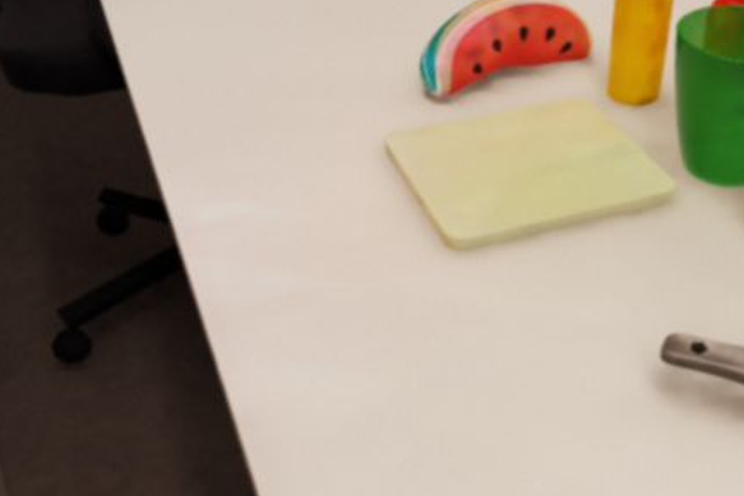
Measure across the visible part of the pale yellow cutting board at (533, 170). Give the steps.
True size ≈ 13.8 cm
Endpoints: (411, 194), (641, 149)
Size in pixels = √((641 - 411)² + (194 - 149)²) = 234 px
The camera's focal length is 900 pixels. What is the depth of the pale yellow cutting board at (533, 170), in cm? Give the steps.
Depth = focal length × true size / size in pixels = 900 × 13.8 / 234 = 53.1 cm
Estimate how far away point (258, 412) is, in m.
0.367
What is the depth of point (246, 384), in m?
0.380
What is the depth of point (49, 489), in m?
1.290
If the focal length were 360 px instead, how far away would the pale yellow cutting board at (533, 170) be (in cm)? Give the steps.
Depth = focal length × true size / size in pixels = 360 × 13.8 / 234 = 21.2 cm
